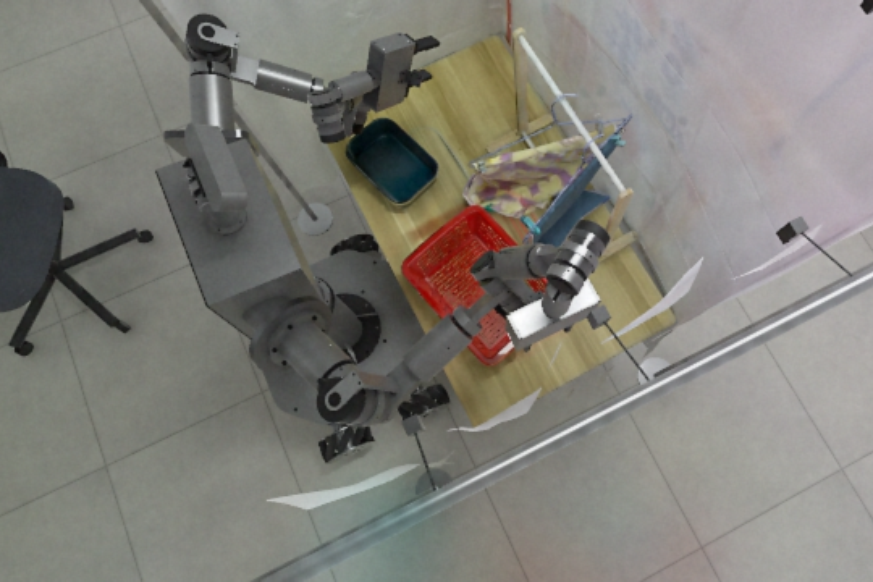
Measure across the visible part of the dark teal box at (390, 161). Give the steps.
Physical size ≈ 16.7 cm
Opposite edges: (371, 182), (413, 139)
Apparent size = √((413 - 371)² + (182 - 139)²) = 60 px
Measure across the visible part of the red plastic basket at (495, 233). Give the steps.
Physical size ≈ 26.7 cm
Opposite edges: (422, 295), (500, 226)
Apparent size = √((500 - 422)² + (295 - 226)²) = 104 px
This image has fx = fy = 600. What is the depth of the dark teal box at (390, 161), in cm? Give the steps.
Depth = focal length · physical size / apparent size = 600 · 16.7 / 60 = 167.0 cm
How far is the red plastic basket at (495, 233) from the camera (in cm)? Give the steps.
Depth = focal length · physical size / apparent size = 600 · 26.7 / 104 = 154.0 cm
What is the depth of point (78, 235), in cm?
241.0
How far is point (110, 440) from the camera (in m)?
2.202
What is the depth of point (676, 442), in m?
2.218
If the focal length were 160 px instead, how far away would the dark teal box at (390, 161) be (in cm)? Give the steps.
Depth = focal length · physical size / apparent size = 160 · 16.7 / 60 = 44.5 cm
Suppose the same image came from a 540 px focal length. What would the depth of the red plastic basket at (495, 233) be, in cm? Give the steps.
Depth = focal length · physical size / apparent size = 540 · 26.7 / 104 = 138.6 cm
